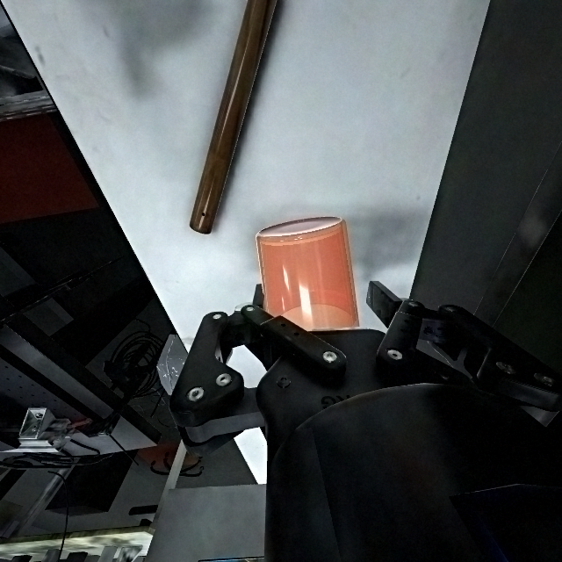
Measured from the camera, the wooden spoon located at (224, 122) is 4.5in away.
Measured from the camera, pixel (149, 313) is 50.2in away.
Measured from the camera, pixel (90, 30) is 4.0in away.
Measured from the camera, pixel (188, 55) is 4.3in away.
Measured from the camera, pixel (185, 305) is 7.5in away.
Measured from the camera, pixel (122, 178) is 5.4in away.
